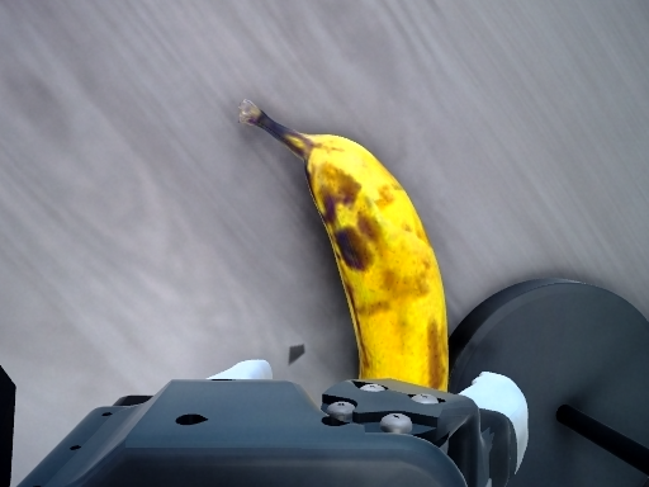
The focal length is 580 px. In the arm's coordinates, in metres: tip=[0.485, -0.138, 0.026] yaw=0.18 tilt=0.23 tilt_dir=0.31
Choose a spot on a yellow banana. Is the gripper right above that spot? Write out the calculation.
Yellow banana: pixel (368, 230)
Where the gripper would land: (276, 328)
Error right in the image ~ 0.029 m
Error up in the image ~ 0.042 m
Image right, in the arm's axes = (cos(yaw), sin(yaw)) = (cos(0.18), sin(0.18)) = (0.984, 0.179)
Image up, in the arm's axes = (-sin(yaw), cos(yaw)) = (-0.179, 0.984)
Move = error right * image right + error up * image up = 0.029 * (0.984, 0.179) + 0.042 * (-0.179, 0.984) = (0.021, 0.047) m
Target = tip + move = (0.485, -0.138) + (0.021, 0.047) = (0.506, -0.091) m
Distance to move = sqrt(0.021**2 + 0.047**2) = 0.051 m
Lined up (within 0.02 m)? 0.051 >= 0.02, so no
